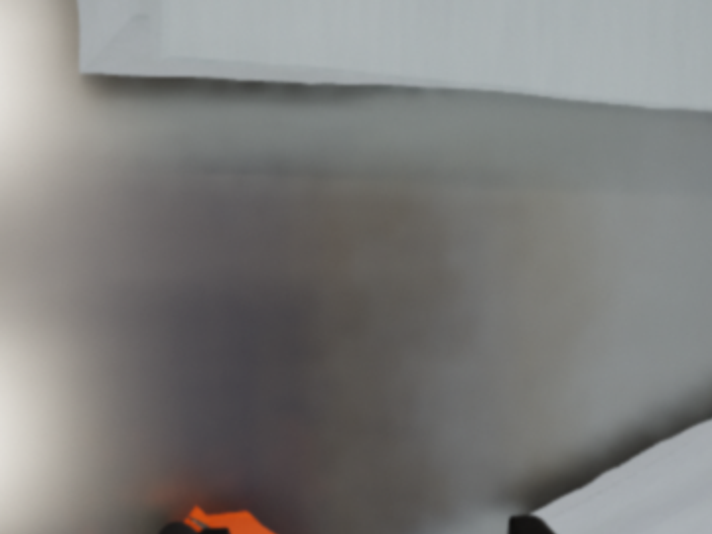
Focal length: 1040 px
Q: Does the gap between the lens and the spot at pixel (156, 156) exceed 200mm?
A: Yes
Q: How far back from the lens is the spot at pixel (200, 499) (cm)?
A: Around 26.8cm.
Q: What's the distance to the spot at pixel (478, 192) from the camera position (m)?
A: Its depth is about 0.303m.
